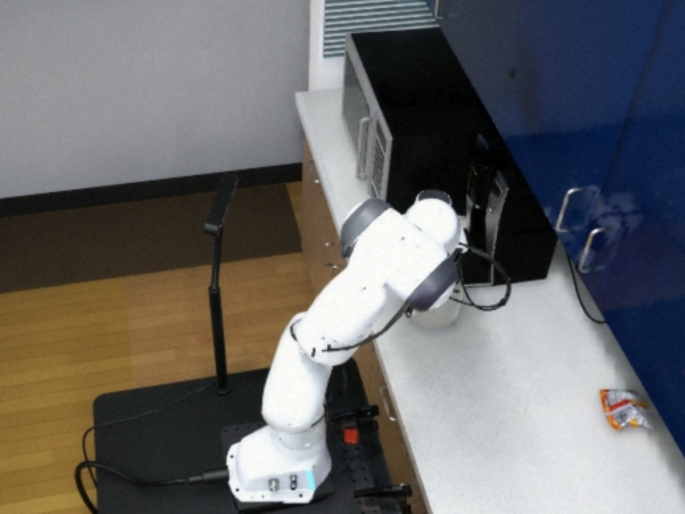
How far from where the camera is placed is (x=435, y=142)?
2.311 metres

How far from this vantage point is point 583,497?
77.19 inches

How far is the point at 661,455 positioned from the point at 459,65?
1.184m

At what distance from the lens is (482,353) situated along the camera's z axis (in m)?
2.225

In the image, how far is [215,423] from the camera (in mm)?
2008

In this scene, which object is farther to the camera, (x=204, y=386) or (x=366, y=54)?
(x=366, y=54)

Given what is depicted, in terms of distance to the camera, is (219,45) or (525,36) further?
(219,45)

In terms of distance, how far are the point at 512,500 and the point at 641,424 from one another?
373 millimetres

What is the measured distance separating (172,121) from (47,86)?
502 mm

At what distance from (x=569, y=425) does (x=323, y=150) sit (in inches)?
45.28

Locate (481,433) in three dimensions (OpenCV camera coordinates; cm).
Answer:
(32.4, 41.2, 206.1)

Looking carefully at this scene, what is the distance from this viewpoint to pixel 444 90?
7.969ft

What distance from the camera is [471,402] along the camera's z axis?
6.959 feet

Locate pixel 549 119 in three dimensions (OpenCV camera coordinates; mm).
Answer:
(394, -261, 1676)

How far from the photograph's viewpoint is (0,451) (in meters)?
2.918

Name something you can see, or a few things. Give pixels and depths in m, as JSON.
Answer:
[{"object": "snack bag", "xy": [631, 404], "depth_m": 2.077}, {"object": "cabinet door", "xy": [567, 138], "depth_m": 1.611}]

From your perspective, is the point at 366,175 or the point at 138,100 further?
the point at 138,100

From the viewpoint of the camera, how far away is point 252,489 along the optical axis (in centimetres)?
183.4
